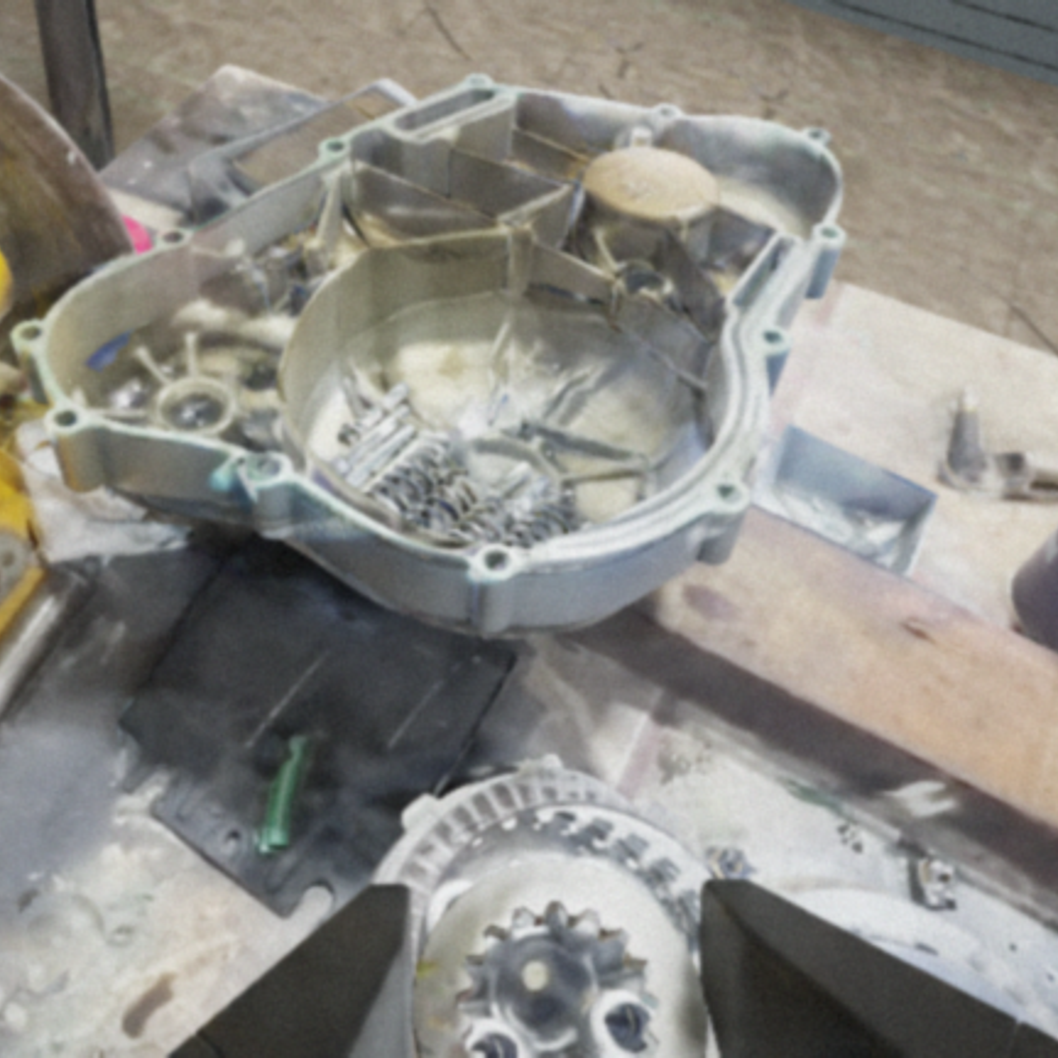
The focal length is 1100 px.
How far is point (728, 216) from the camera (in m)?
0.388
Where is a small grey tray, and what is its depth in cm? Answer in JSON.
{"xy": [831, 476], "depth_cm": 43.1}
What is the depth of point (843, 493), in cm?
43.3
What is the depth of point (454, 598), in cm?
28.9
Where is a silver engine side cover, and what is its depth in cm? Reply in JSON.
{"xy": [407, 231], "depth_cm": 40.3}
